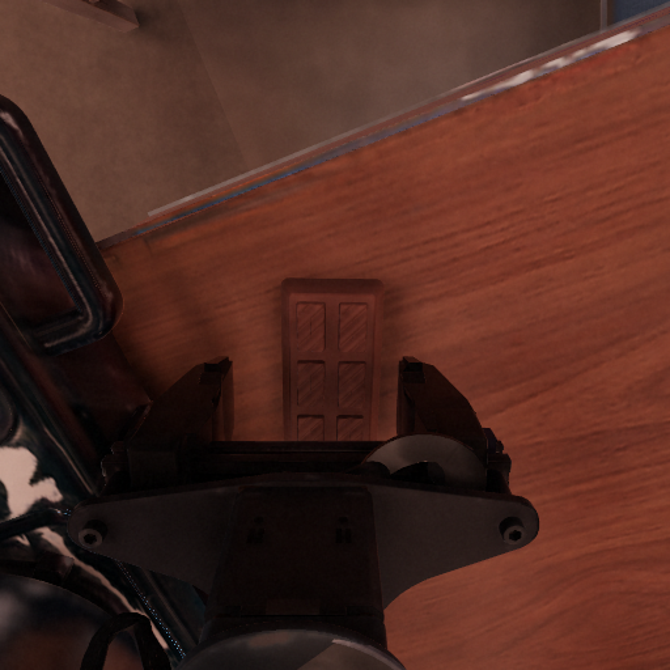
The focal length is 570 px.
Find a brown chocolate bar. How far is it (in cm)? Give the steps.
Location: (325, 394)
Opposite edges: (281, 359), (380, 359)
Span in pixels = 380 - 281 = 99 px
Physical span: about 3.4 cm
Distance from the camera = focal length * physical span / span in pixels = 570 * 3.4 / 99 = 19.6 cm
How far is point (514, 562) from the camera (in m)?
0.24
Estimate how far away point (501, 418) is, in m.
0.21
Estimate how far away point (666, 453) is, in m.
0.22
